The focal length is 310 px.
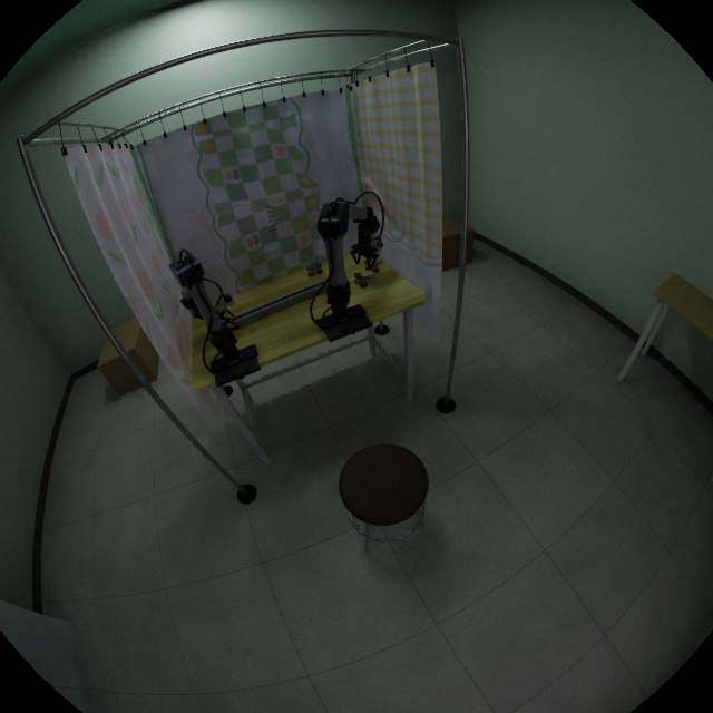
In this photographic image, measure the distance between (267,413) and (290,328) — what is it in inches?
33.05

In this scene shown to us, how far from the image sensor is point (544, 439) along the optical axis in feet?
4.879

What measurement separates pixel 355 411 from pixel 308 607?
112.4 centimetres

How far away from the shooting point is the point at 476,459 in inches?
58.53

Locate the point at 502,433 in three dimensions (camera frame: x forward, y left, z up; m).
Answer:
(1.566, -0.821, -0.434)

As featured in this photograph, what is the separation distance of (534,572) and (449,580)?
404 millimetres

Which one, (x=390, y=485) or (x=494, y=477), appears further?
(x=494, y=477)

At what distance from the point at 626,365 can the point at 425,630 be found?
6.602 feet

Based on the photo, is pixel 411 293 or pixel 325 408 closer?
pixel 411 293

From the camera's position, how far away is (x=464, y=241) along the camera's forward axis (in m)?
1.055

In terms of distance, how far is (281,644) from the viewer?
909mm

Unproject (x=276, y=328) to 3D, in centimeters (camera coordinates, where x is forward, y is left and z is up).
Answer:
(126.8, 33.5, 11.9)

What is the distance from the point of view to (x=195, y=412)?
194.8 cm

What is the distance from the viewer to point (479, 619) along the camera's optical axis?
2.969 feet

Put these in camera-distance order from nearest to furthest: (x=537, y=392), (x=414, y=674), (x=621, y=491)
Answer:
1. (x=414, y=674)
2. (x=621, y=491)
3. (x=537, y=392)

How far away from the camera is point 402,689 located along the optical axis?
2.370 ft

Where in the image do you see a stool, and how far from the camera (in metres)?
[386,491], 0.989 metres

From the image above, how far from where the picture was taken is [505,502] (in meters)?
1.284

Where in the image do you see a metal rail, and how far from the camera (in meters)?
[302, 295], 1.366 meters
